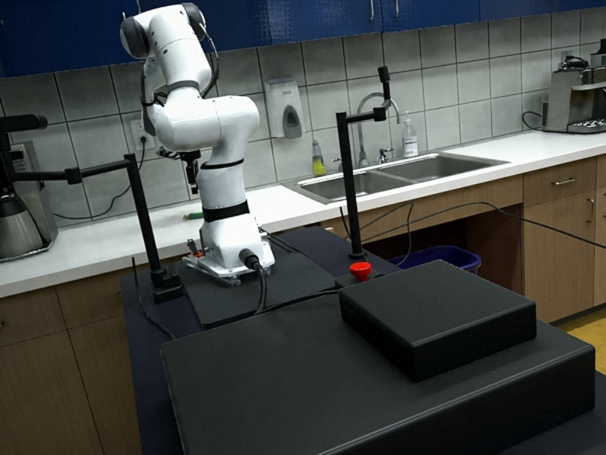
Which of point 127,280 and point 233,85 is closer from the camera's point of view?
point 127,280

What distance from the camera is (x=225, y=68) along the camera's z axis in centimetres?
217.1

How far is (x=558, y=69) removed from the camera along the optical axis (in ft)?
8.28

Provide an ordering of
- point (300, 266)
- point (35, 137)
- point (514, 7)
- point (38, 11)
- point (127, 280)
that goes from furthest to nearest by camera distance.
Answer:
point (514, 7) → point (35, 137) → point (38, 11) → point (127, 280) → point (300, 266)

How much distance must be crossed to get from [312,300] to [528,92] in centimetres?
240.2

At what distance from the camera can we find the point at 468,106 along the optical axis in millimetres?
2641

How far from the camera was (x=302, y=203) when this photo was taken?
1.91 m

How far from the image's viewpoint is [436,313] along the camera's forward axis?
2.082ft

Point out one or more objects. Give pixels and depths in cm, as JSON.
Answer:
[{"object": "countertop appliance", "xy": [572, 106], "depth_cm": 248.6}]

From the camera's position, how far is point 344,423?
541 millimetres

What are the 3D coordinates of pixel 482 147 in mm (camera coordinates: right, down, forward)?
(869, -386, 2497)

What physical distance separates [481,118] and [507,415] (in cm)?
235.3

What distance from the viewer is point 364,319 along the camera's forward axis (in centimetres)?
67.9

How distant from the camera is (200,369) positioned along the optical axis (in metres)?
0.69

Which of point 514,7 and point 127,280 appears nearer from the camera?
point 127,280

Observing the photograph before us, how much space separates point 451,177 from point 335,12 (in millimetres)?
758

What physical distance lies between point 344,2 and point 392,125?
2.436ft

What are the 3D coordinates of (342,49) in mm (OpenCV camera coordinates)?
(181, -808, 2336)
